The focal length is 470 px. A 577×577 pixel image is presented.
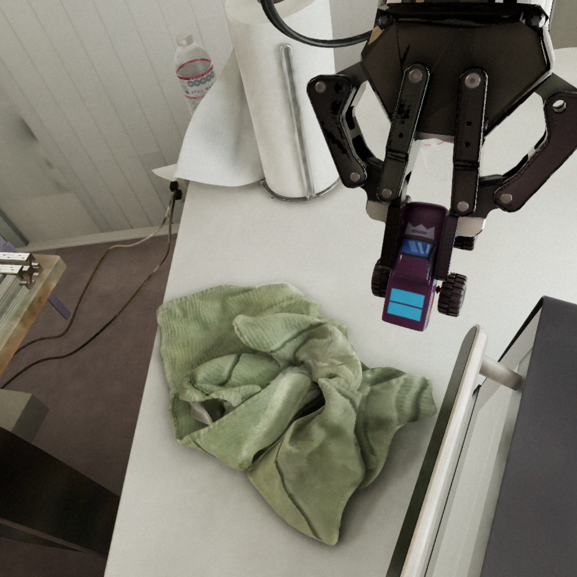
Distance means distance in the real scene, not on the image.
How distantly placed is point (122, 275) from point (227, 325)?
127.4 centimetres

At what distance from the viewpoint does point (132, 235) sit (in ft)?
6.103

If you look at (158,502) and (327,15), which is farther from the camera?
(327,15)

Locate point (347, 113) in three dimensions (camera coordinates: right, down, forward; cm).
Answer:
(3.2, -9.5, 24.6)

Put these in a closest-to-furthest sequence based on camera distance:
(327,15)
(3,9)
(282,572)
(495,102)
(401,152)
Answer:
1. (495,102)
2. (401,152)
3. (282,572)
4. (327,15)
5. (3,9)

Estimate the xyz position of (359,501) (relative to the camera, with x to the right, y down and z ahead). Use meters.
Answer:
(0.067, 0.201, 0.457)

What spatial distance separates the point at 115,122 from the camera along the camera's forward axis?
1.499 meters

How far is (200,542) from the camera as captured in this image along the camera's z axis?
0.460 m

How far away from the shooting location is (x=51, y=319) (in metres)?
1.675

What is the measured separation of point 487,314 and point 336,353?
19.3 centimetres

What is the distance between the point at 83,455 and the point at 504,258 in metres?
1.241

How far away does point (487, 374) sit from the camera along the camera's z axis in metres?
0.306

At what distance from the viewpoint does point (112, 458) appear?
132.5 cm

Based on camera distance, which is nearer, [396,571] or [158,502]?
[396,571]

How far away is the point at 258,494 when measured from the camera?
0.477m

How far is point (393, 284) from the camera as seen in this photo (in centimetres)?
26.0

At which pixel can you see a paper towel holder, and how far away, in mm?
(304,136), 620 mm

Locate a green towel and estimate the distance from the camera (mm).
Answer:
(235,367), 531 mm

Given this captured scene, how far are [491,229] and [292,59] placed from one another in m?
0.345
